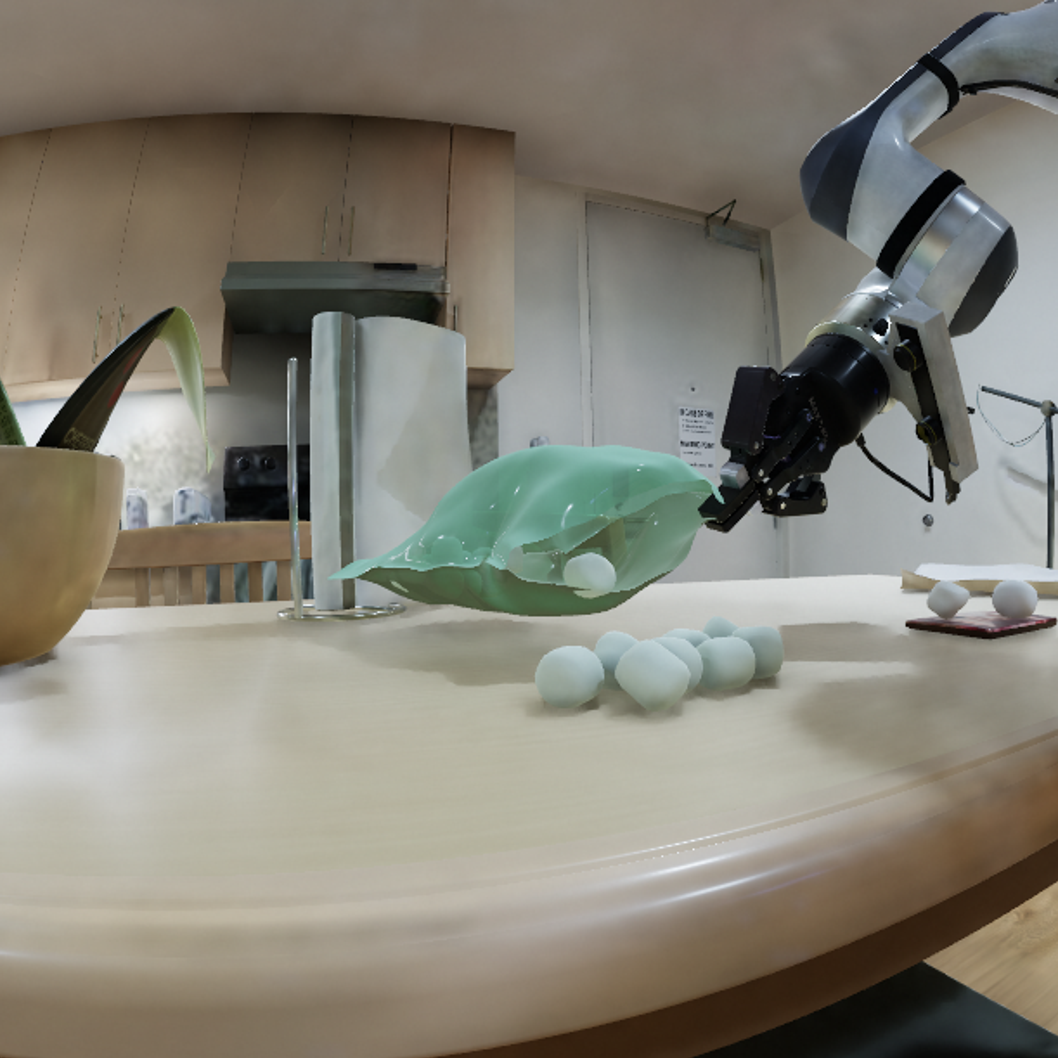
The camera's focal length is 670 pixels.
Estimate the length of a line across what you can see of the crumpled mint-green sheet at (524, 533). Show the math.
True span ≈ 9.9 cm
Edges: (524, 450), (524, 616)
Span in the image = 616 - 450 = 166 px
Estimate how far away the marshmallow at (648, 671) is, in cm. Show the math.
True span ≈ 2.6 cm
Edges: (627, 652), (678, 698)
Span in the image = √((678 - 627)² + (698 - 652)²) = 69 px
Distance from the camera = focal length · true span / span in the image = 670 · 2.6 / 69 = 25.2 cm
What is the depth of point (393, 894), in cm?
11.4
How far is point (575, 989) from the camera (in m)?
0.110
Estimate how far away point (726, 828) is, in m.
0.140
